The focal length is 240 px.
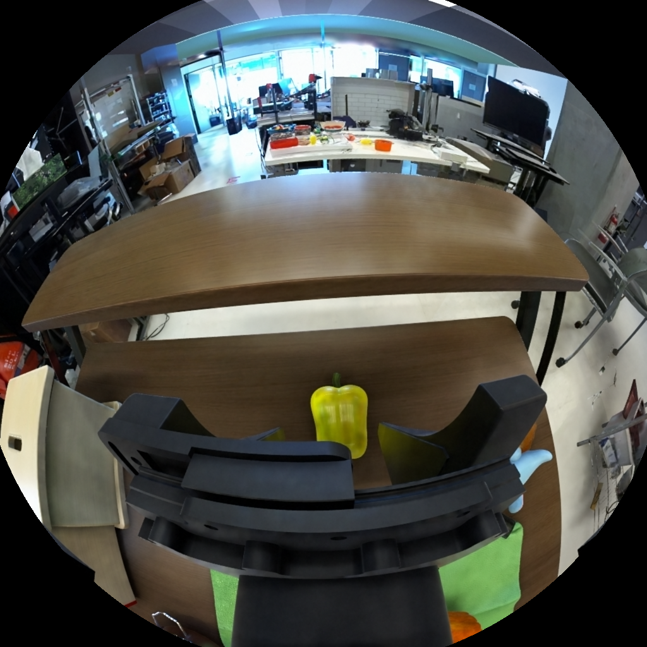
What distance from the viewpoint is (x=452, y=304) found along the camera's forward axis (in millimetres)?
1134

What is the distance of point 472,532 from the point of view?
25mm

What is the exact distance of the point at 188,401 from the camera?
0.21m

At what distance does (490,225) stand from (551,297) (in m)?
1.82

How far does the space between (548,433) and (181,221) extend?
1.400ft

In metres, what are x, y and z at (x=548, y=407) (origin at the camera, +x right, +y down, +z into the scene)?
(1.138, 0.424, 0.770)

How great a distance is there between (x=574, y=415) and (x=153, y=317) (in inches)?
97.28

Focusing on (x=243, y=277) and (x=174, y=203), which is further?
(x=174, y=203)

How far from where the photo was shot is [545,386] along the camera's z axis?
2.723ft

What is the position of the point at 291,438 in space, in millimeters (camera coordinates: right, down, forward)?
(-28, 100, 189)

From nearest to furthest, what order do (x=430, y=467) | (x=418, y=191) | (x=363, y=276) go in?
(x=430, y=467) → (x=363, y=276) → (x=418, y=191)

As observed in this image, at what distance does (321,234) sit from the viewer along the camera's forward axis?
134mm

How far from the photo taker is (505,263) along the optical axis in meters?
0.12

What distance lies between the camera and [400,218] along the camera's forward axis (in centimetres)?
14.4

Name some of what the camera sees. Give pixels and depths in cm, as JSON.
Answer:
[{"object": "yellow bell pepper", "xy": [342, 412], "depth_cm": 16.1}]

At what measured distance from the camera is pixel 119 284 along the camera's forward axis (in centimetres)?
12.5

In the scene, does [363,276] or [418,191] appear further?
[418,191]

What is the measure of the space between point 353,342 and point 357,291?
124 millimetres
